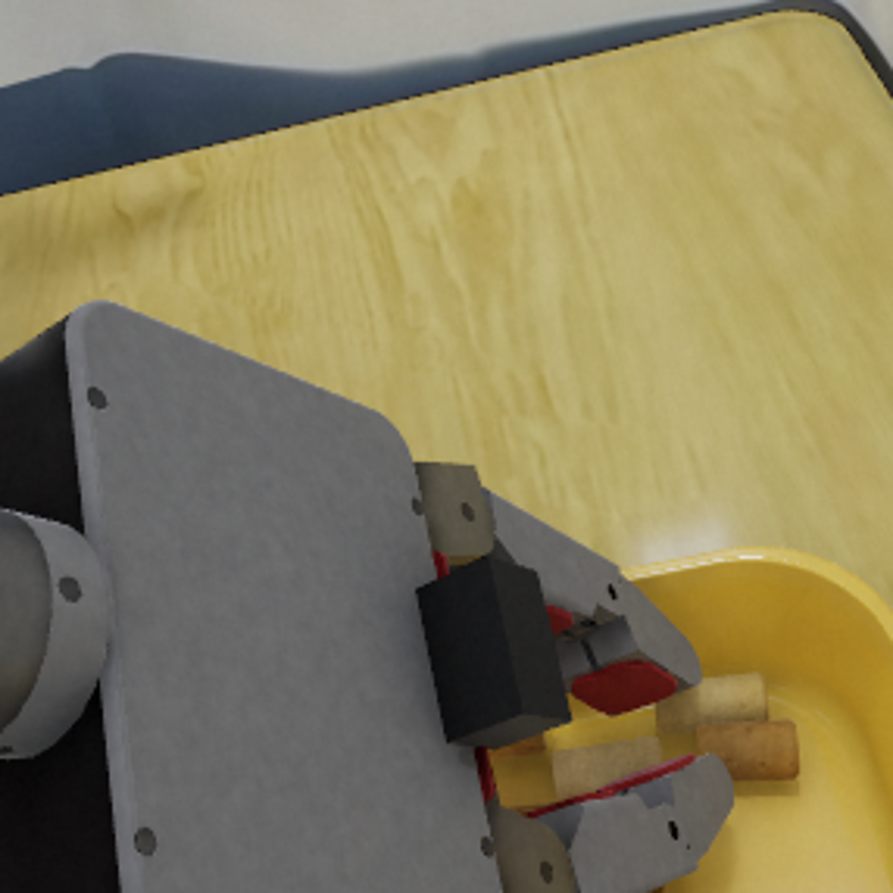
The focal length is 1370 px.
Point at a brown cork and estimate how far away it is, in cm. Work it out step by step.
Location: (775, 750)
Edges: (696, 749), (799, 749)
Span in pixels = 799 - 696 = 103 px
Actual span ~ 3.5 cm
Distance = focal length * actual span / span in pixels = 1370 * 3.5 / 103 = 46.6 cm
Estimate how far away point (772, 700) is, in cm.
50.9
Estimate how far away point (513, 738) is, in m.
0.337
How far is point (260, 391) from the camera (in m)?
0.321
